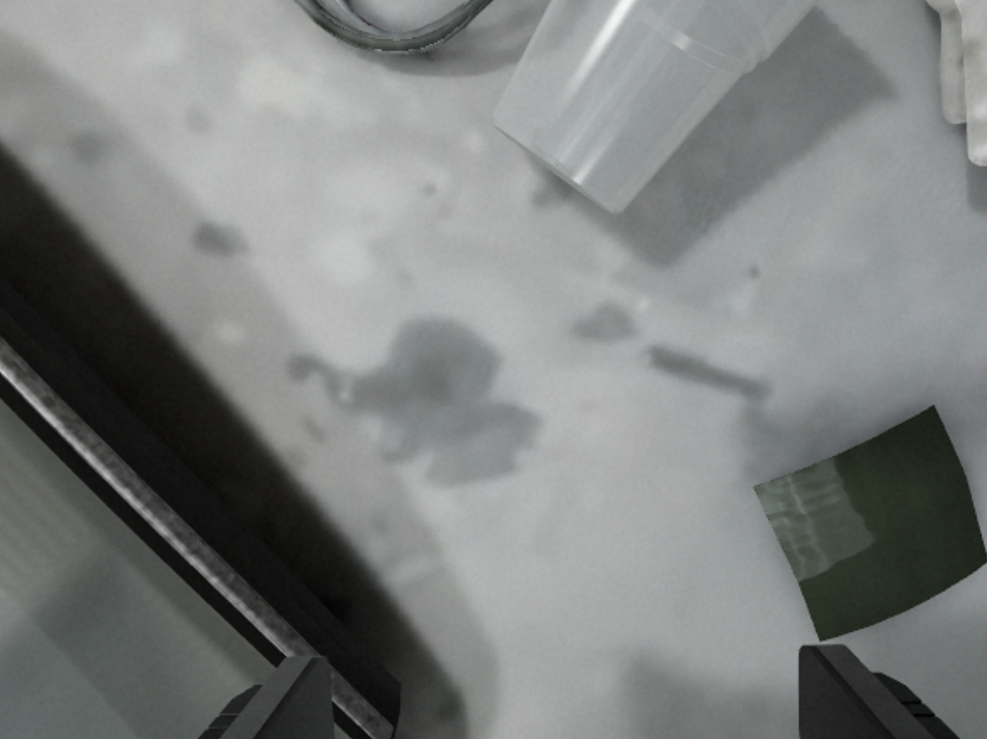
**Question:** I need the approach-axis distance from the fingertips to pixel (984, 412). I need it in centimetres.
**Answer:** 15.2 cm.

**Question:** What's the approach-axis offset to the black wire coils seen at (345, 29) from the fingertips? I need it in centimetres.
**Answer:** 10.9 cm ahead.

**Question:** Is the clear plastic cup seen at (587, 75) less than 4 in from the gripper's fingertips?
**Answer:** nope

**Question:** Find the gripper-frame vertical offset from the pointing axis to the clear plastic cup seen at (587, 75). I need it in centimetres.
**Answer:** Shift 13.6 cm up.

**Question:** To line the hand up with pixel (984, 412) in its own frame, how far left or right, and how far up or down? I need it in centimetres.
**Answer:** It's 16.0 cm to the right and 3.8 cm up.

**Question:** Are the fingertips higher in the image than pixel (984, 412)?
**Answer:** Nope.

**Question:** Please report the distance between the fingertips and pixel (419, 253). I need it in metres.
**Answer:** It measures 0.163 m.

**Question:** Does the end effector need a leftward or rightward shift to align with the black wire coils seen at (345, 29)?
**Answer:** Left.

